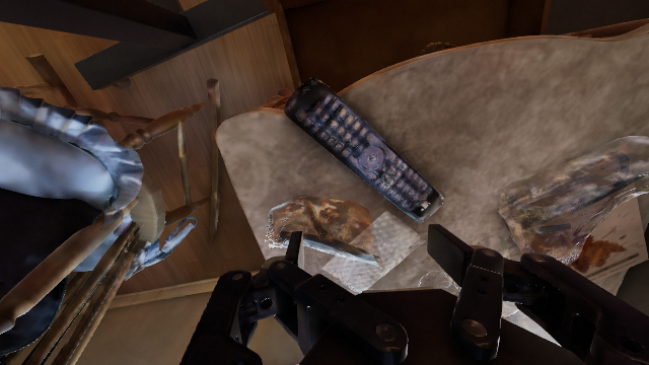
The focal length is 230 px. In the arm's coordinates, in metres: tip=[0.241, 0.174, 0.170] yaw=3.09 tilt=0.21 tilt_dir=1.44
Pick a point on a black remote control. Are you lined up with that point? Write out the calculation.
Black remote control: at (416, 192)
Going straight down, the gripper lands at: (344, 173)
Gap right in the image ≈ 0.078 m
Gap up in the image ≈ -0.016 m
Image right, in the arm's axes = (cos(yaw), sin(yaw)) = (cos(3.09), sin(3.09)) = (-0.999, 0.052)
Image up, in the arm's axes = (-sin(yaw), cos(yaw)) = (-0.052, -0.999)
Move = gap right × image right + gap up × image up = 0.078 × (-0.999, 0.052) + (-0.016) × (-0.052, -0.999) = (-0.077, 0.020) m
Goal = tip + move = (0.241, 0.174) + (-0.077, 0.020) = (0.164, 0.194) m
Length of the move = √((-0.077)² + 0.020²) = 0.080 m
Lined up (within 0.02 m)? 0.080 ≥ 0.02, so no
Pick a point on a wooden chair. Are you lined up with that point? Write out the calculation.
Wooden chair: at (56, 267)
Going straight down, the gripper lands at: (344, 173)
Gap right in the image ≈ -0.397 m
Gap up in the image ≈ -0.114 m
Image right, in the arm's axes = (cos(yaw), sin(yaw)) = (cos(3.09), sin(3.09)) = (-0.999, 0.052)
Image up, in the arm's axes = (-sin(yaw), cos(yaw)) = (-0.052, -0.999)
Move = gap right × image right + gap up × image up = -0.397 × (-0.999, 0.052) + (-0.114) × (-0.052, -0.999) = (0.403, 0.093) m
Goal = tip + move = (0.241, 0.174) + (0.403, 0.093) = (0.644, 0.267) m
Length of the move = √(0.403² + 0.093²) = 0.414 m
Lined up (within 0.02 m)? 0.414 ≥ 0.02, so no
